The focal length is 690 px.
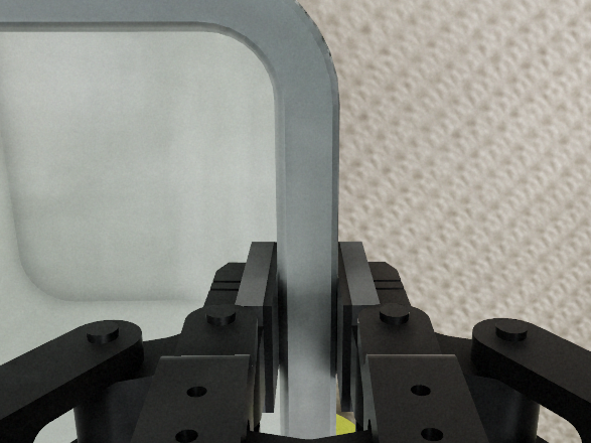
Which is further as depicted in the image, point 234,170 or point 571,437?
point 571,437

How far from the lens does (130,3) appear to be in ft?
0.381

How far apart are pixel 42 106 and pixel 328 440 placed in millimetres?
229

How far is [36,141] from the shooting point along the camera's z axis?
0.281 m

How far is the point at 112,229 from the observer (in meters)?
0.293

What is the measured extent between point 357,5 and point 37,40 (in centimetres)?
12.4

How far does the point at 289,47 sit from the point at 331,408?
7.3 centimetres

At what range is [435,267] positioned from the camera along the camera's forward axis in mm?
303

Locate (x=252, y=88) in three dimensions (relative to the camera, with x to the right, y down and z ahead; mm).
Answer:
(-17, -53, 274)

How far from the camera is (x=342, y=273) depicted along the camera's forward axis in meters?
0.136

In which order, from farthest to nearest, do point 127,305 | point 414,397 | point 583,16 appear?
point 127,305, point 583,16, point 414,397

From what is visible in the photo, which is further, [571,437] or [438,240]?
[571,437]

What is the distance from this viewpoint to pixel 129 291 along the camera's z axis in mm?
301

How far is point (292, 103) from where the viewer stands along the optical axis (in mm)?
121

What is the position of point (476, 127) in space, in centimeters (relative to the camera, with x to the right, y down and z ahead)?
(7.5, -3.9, 28.3)

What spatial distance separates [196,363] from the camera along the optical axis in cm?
9.1

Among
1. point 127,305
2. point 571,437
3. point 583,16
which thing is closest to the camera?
point 583,16

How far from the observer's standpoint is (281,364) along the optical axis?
0.142 m

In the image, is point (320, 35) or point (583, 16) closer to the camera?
point (320, 35)

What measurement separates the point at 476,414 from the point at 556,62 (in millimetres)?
229

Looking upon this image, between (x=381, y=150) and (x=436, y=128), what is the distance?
0.080 ft

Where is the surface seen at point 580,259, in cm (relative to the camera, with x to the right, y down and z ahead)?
(12.6, 1.7, 30.1)

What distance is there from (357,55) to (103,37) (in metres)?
0.099
